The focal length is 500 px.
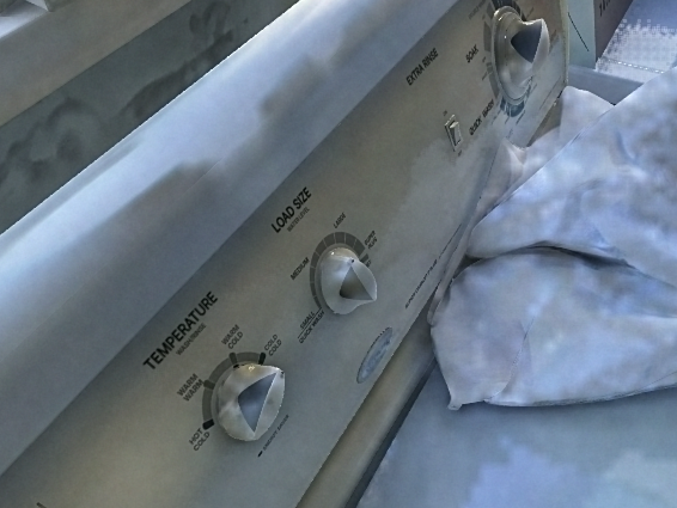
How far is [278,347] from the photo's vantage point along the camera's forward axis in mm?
265

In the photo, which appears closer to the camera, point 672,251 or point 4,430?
point 4,430

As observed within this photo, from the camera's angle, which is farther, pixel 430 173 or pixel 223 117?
pixel 430 173

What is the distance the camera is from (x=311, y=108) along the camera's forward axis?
0.32 m

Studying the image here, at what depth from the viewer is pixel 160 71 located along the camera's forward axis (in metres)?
0.52

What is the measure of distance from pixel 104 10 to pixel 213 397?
0.33 m

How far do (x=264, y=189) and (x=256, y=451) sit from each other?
0.457 feet

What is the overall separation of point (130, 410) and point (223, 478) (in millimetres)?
61

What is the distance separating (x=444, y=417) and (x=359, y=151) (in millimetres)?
187

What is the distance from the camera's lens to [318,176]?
0.31 metres

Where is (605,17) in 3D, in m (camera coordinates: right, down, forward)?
(0.304, -0.254, 0.691)

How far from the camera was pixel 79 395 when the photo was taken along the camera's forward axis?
19.2 centimetres

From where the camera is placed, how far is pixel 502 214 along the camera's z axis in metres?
0.41

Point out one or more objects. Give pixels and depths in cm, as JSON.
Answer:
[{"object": "white cloth", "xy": [585, 221], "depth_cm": 38.7}]

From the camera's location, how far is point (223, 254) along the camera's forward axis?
253 mm

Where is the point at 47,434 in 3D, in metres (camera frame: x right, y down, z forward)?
(-0.117, 0.073, 0.181)

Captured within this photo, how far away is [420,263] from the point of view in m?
0.38

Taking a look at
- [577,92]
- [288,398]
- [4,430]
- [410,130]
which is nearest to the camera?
[4,430]
